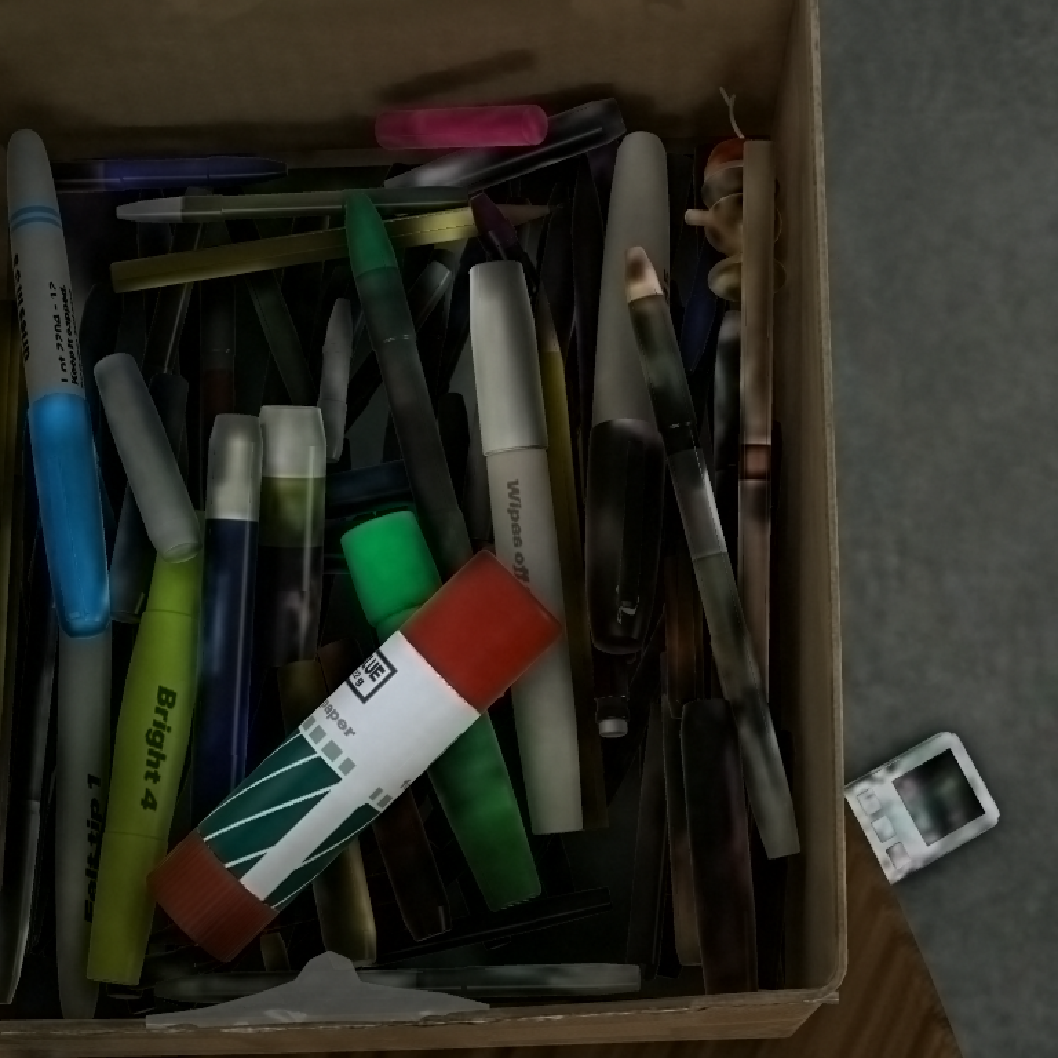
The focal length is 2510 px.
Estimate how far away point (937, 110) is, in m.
1.164
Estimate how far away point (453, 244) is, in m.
0.644
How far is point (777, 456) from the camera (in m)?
0.599
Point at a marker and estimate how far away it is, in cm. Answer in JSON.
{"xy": [212, 777], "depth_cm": 56.3}
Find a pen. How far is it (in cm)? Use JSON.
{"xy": [401, 201], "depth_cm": 60.5}
